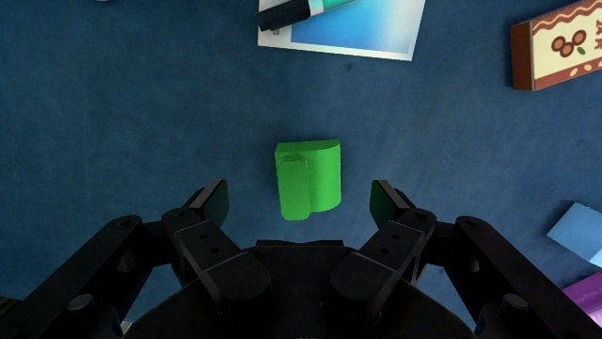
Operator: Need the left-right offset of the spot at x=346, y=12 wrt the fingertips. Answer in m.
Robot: Right by 0.042 m
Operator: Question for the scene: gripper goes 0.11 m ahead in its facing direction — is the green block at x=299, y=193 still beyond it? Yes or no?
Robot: No
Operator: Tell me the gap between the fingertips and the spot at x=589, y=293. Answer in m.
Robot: Approx. 0.415 m
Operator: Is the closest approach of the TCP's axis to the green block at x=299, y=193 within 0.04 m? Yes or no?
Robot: Yes
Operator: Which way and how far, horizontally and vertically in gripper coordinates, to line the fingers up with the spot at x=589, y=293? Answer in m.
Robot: Right by 0.359 m, down by 0.185 m
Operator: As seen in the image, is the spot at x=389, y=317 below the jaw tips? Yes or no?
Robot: Yes
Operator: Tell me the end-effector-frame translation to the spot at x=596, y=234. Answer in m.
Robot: Right by 0.307 m, down by 0.086 m, forward by 0.077 m
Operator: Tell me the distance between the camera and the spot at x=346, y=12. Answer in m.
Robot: Approx. 0.220 m
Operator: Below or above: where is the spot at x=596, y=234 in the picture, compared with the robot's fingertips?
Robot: Below
